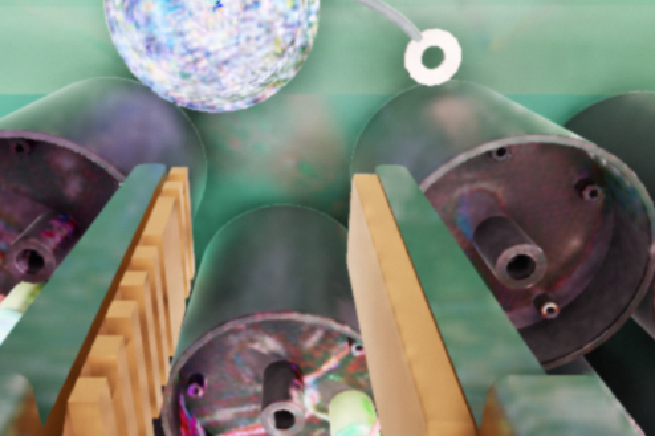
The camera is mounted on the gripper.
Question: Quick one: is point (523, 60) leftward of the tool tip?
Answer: Nope.

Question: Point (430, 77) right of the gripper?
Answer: Yep.

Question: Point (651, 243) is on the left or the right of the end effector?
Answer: Relative to the gripper, point (651, 243) is on the right.

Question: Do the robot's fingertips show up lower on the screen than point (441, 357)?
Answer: Nope.

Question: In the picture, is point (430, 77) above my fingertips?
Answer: Yep.

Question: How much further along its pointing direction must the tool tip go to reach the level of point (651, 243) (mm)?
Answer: Projected onto the approach axis, the distance from the fingertips to point (651, 243) comes to 58 millimeters.

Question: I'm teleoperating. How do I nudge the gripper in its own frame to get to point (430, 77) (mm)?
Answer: In the tool frame, the offset from the fingertips to point (430, 77) is 53 millimeters to the right, 11 millimeters down and 113 millimeters forward.

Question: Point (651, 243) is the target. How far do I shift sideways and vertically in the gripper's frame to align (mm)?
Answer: The alignment correction needed for point (651, 243) in the gripper frame is 102 millimeters to the right and 42 millimeters down.

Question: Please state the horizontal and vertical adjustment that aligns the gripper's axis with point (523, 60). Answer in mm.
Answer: To line the gripper up with point (523, 60) in its own frame, it should move 98 millimeters to the right and 12 millimeters down.

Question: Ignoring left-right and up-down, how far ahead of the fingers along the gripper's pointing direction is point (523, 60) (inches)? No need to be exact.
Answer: Only counting the approach direction, point (523, 60) is forward of the fingertip plane by 6 inches.

